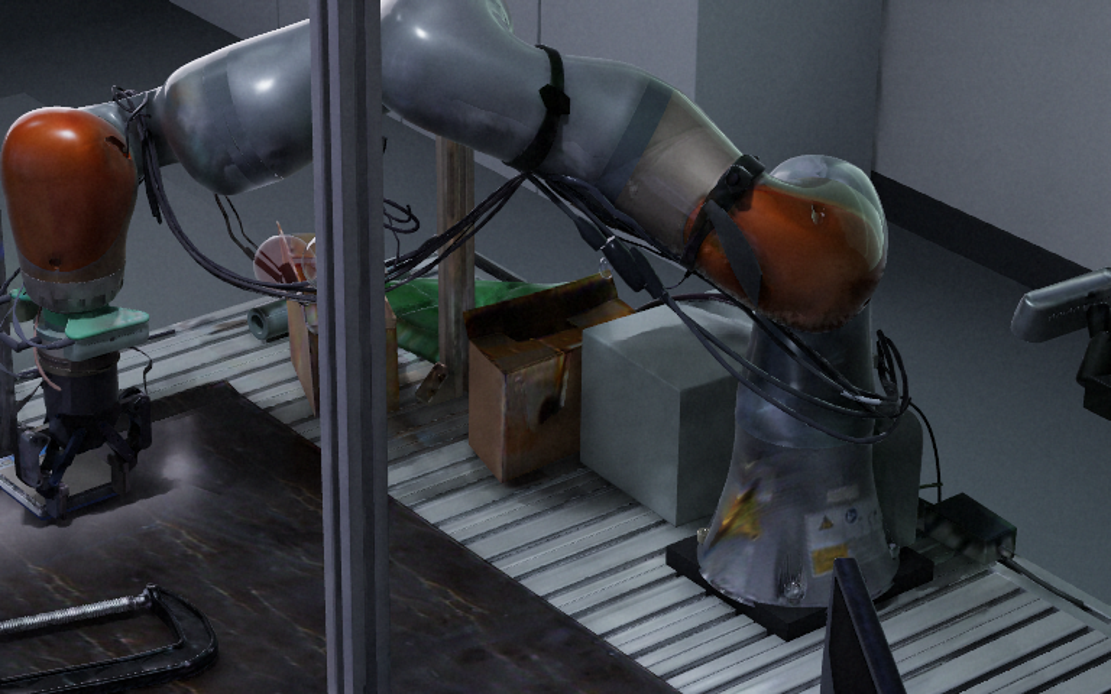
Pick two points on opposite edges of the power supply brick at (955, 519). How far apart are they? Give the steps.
Real size ~ 8.5 cm
Edges: (931, 505), (999, 546)
Size in pixels = sqrt((999 - 931)**2 + (546 - 505)**2) = 79 px
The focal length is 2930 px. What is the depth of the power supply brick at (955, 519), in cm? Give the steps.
Depth = focal length * real size / size in pixels = 2930 * 8.5 / 79 = 315.3 cm
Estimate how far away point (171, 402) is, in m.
3.216
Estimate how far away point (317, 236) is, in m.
1.717
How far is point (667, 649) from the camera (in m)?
2.790
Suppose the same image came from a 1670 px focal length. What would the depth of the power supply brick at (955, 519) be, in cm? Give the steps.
Depth = focal length * real size / size in pixels = 1670 * 8.5 / 79 = 179.7 cm
